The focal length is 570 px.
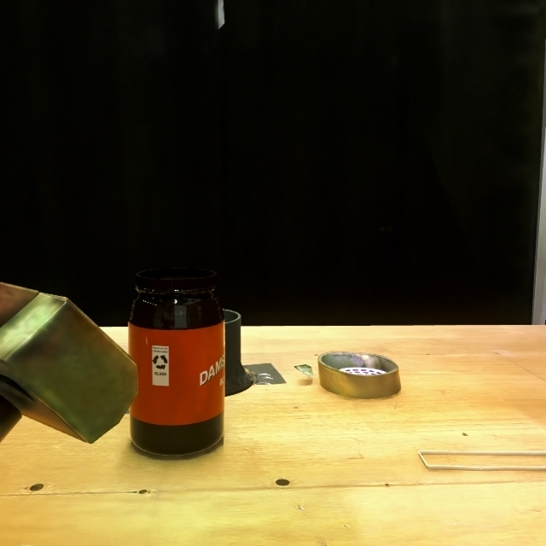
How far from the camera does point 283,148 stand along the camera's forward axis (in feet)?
3.462

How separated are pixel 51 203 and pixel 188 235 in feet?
0.822

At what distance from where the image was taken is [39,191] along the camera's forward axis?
3.324ft

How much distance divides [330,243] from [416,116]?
11.17 inches

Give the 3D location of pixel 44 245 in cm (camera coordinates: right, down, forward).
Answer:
(-41.2, -5.0, 103.0)

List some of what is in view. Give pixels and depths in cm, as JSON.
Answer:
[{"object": "jar", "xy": [172, 343], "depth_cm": 39.6}, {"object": "short round cylinder", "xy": [383, 381], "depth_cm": 53.5}]

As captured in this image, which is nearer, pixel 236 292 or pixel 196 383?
pixel 196 383

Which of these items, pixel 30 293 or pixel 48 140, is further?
pixel 48 140

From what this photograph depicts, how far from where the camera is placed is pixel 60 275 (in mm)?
1040

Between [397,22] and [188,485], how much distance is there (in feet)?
3.008

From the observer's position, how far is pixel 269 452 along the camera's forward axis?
423 mm

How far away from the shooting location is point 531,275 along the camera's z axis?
1069 mm

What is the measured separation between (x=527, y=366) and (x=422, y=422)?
0.753 feet

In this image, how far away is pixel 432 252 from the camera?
1.099 metres

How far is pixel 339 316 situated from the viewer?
1.093 meters

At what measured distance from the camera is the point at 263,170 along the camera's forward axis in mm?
1067

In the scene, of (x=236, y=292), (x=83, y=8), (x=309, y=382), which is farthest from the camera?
(x=236, y=292)

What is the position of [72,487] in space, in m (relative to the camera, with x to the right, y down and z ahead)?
(-0.130, 0.139, 0.370)
